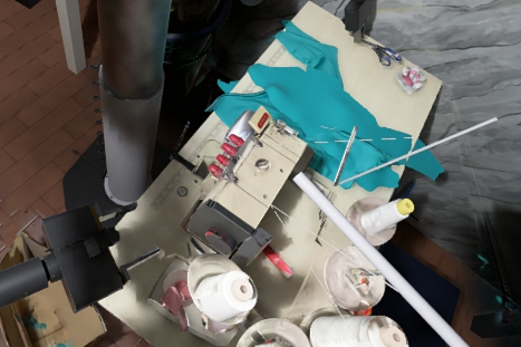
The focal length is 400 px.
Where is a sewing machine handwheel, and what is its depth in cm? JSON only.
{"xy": [229, 244], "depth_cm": 82.5}
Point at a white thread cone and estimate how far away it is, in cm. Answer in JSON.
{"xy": [221, 288], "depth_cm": 54.1}
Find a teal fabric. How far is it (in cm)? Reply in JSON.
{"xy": [290, 96], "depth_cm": 119.0}
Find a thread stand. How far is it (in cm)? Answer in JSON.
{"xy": [341, 288], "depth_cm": 76.4}
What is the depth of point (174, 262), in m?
0.852
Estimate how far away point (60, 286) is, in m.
1.561
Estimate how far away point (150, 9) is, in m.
0.793
